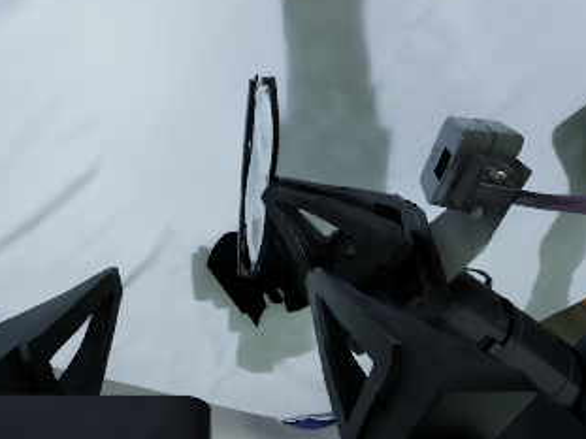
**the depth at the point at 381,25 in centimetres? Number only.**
27.1

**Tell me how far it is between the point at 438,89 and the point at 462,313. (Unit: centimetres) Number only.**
22.6

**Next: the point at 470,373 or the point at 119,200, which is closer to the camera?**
point at 470,373

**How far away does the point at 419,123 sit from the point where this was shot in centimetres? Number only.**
34.6

